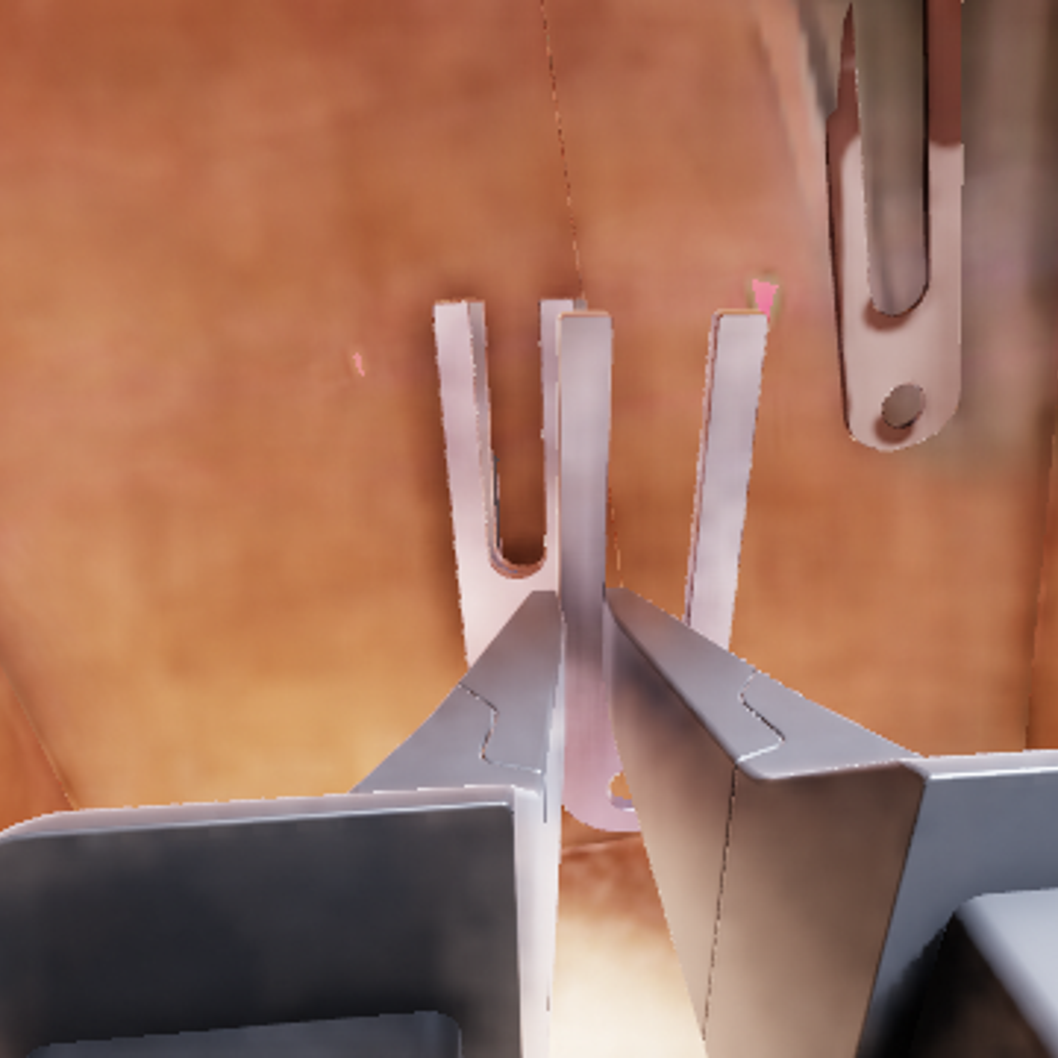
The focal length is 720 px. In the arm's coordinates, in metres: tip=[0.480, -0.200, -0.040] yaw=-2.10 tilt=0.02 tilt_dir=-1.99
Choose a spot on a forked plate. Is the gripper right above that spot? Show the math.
Forked plate: pixel (897, 362)
Where the gripper would land: (548, 519)
Gap right in the image ≈ 0.075 m
Gap up in the image ≈ 0.029 m
Image right, in the arm's axes = (cos(yaw), sin(yaw)) = (cos(-2.10), sin(-2.10)) = (-0.505, -0.863)
Image up, in the arm's axes = (-sin(yaw), cos(yaw)) = (0.863, -0.505)
Move = gap right × image right + gap up × image up = 0.075 × (-0.505, -0.863) + 0.029 × (0.863, -0.505) = (-0.013, -0.079) m
New position = tip + move = (0.480, -0.200) + (-0.013, -0.079) = (0.467, -0.279) m
Length of the move = √((-0.013)² + (-0.079)²) = 0.080 m
Lined up (within 0.02 m)? 0.080 ≥ 0.02, so no
